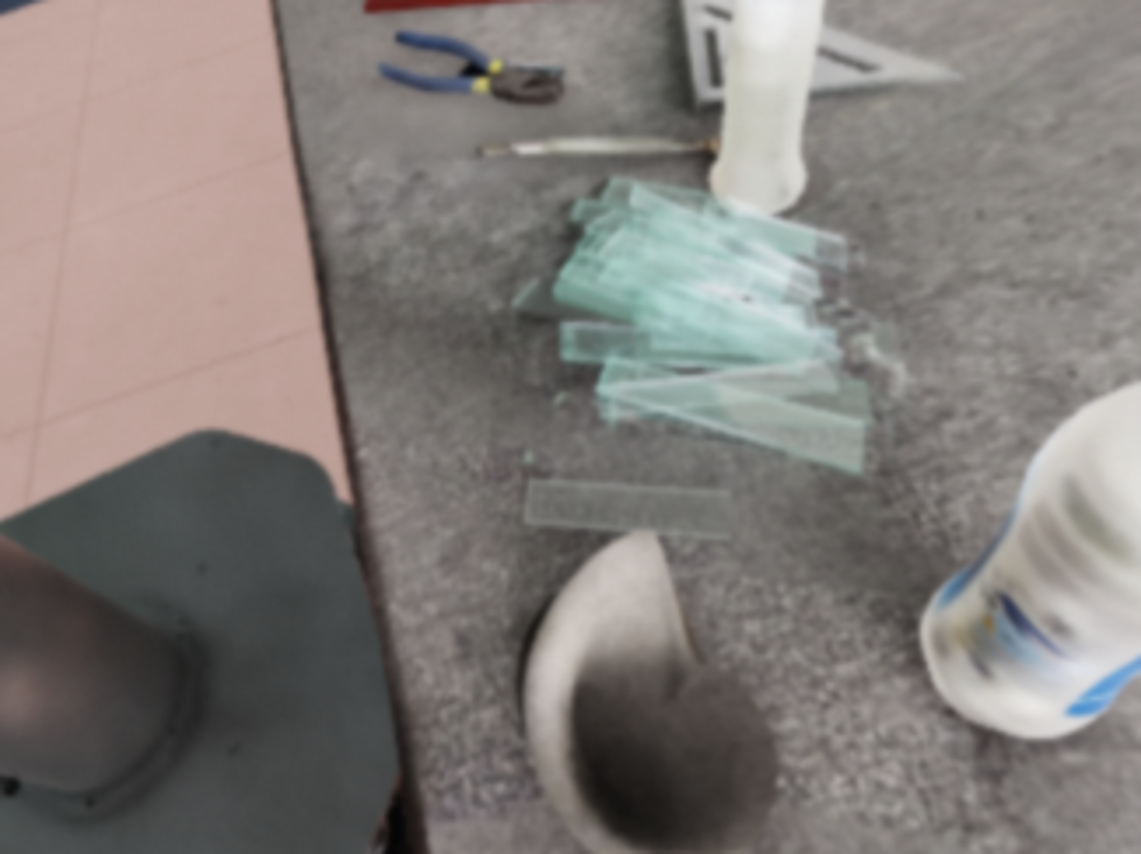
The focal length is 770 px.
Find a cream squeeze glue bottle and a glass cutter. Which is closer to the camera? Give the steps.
Cream squeeze glue bottle: pixel (789, 50), depth ≈ 41.1 cm
Glass cutter: pixel (642, 145), depth ≈ 55.5 cm
Comparison: 41.1 < 55.5
Closer: cream squeeze glue bottle
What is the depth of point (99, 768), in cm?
68.3
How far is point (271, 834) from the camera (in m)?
0.66
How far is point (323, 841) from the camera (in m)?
0.65
